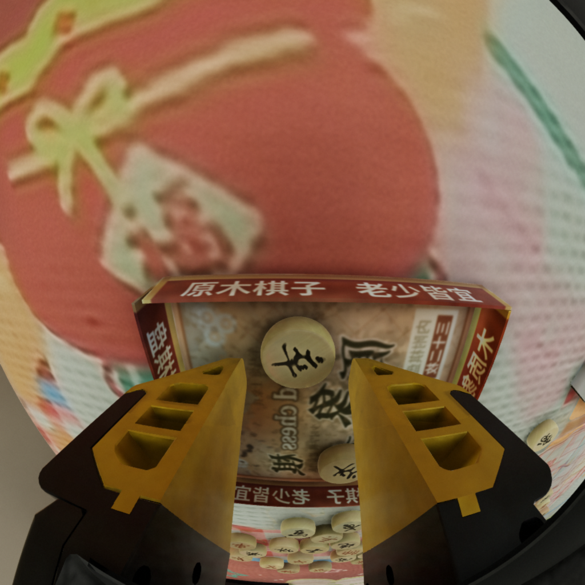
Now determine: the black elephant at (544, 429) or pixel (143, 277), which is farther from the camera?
the black elephant at (544, 429)
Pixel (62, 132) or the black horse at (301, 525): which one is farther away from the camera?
the black horse at (301, 525)
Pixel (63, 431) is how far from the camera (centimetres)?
14.4 cm
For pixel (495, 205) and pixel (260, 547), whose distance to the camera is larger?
pixel (260, 547)
